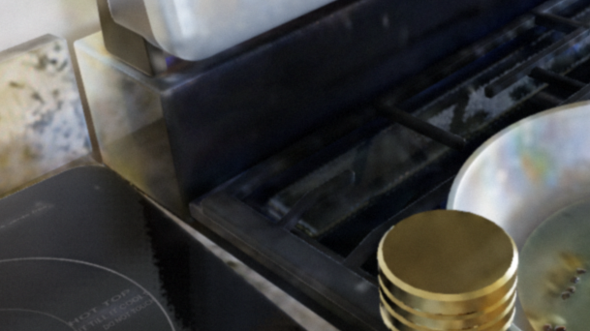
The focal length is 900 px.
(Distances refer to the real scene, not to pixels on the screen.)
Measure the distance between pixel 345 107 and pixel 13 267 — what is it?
31.2cm

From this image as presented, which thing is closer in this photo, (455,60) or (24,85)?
(24,85)

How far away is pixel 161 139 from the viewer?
63.2 cm

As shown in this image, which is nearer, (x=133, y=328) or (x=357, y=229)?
(x=133, y=328)

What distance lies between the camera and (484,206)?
543 mm

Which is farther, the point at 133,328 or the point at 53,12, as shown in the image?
the point at 53,12

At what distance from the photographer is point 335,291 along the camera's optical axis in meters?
0.54

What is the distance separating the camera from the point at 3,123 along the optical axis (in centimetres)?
66.7

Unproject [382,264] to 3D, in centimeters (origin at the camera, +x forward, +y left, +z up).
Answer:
(19.7, -1.9, -2.2)

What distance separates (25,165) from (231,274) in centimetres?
26.7

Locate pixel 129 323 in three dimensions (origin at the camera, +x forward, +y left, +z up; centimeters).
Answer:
(47.0, 8.4, -8.1)

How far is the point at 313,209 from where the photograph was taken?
65.9cm

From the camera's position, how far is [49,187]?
1.899ft

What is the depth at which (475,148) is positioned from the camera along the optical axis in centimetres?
73.4

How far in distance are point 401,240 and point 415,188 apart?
1.636 ft

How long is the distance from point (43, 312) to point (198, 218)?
178 millimetres

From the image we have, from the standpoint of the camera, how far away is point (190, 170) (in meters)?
0.64

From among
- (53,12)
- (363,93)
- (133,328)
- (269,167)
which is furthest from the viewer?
(363,93)

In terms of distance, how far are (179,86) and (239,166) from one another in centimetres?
9.3

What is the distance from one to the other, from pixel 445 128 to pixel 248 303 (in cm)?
31.8

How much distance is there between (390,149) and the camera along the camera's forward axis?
2.312 feet

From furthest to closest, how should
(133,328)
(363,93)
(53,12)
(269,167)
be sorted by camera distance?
(363,93), (53,12), (269,167), (133,328)

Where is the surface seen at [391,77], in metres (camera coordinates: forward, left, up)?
(0.760, -0.082, 0.075)
